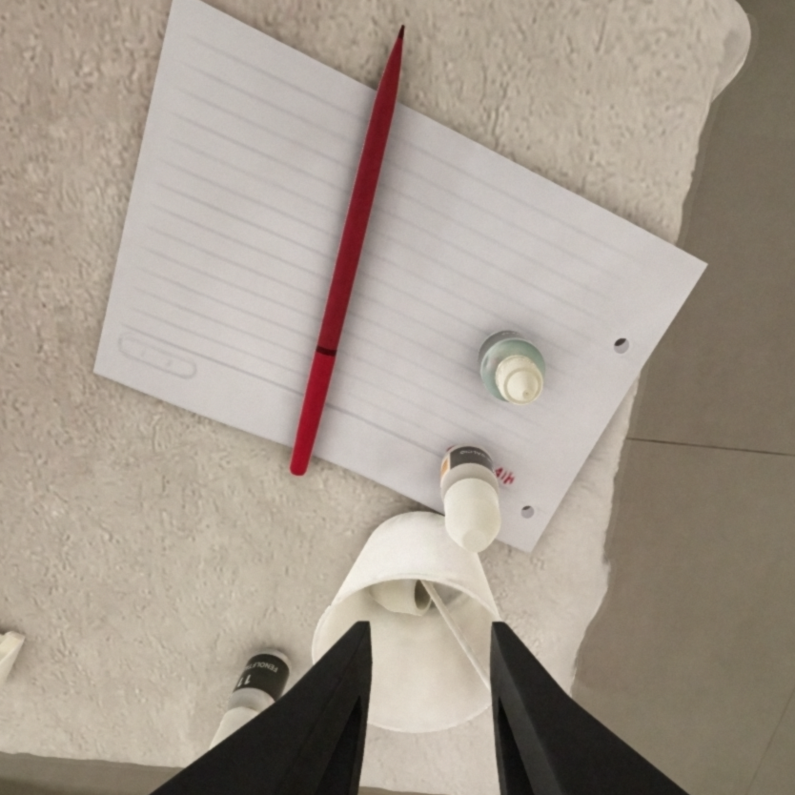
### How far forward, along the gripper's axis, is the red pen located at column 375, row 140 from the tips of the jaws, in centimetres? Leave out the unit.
9.6

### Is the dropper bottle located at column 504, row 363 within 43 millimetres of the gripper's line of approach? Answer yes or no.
No.

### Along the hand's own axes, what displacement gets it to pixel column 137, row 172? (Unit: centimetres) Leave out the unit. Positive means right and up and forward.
(-10.5, 11.1, 10.4)

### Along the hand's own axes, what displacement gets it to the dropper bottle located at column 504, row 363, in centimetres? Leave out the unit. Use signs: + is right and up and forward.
(2.2, 5.1, 6.6)

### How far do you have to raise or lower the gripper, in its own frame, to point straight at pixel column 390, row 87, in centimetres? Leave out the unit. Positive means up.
13.4

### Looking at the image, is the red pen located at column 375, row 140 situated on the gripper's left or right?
left

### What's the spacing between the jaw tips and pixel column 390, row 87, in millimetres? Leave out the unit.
166

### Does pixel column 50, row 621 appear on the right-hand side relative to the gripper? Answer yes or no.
No.

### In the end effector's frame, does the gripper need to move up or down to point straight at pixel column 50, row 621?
down

